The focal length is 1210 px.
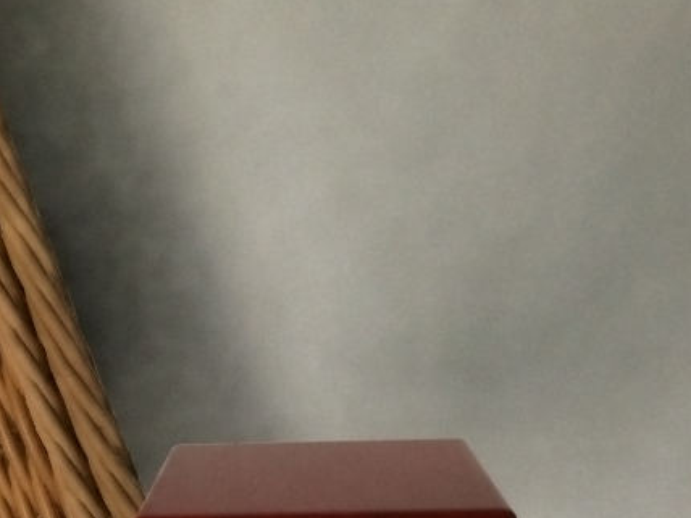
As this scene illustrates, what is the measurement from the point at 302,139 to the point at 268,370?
55 mm

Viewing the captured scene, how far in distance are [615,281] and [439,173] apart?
0.05m

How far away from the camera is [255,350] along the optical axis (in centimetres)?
28.5

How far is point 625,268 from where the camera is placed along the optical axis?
28.7 cm

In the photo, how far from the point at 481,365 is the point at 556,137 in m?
0.06

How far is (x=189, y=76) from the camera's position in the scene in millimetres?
281

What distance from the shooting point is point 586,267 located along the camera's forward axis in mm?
287

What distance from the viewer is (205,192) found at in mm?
282

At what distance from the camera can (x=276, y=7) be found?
0.922 ft

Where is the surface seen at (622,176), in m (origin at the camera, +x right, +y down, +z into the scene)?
(0.064, -0.019, 0.286)

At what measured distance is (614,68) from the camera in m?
0.28

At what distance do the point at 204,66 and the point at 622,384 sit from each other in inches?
4.84

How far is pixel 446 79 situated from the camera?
283 mm

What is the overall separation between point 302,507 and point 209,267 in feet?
0.44

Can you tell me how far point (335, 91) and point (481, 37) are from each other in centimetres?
3.6

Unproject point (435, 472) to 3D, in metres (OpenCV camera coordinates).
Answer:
(0.013, 0.031, 0.176)

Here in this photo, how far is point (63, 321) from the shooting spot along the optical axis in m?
0.22

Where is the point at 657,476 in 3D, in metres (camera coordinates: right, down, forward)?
(0.074, 0.052, 0.290)
